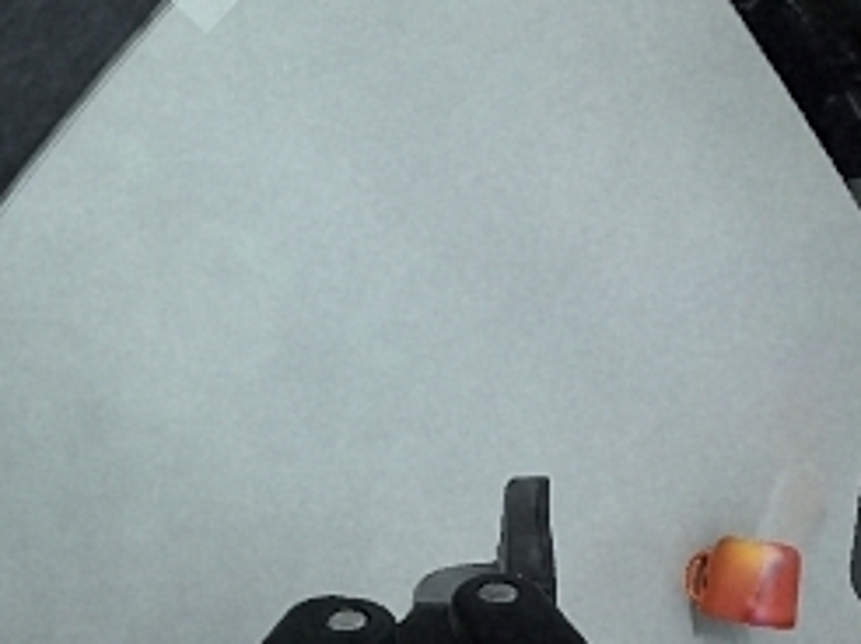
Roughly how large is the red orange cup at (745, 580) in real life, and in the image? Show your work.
Actual size: about 6.5 cm
Edge pixels: (686, 572), (797, 588)
Apparent size = sqrt((797 - 686)^2 + (588 - 572)^2) = 112 px
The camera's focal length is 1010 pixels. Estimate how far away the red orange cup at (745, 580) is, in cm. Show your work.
Distance from the camera = focal length * actual size / apparent size = 1010 * 6.5 / 112 = 58.6 cm
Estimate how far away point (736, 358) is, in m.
0.564
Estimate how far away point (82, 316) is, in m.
0.338
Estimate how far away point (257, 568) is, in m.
0.403
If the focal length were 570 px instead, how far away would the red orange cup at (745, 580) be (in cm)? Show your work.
Distance from the camera = focal length * actual size / apparent size = 570 * 6.5 / 112 = 33.1 cm
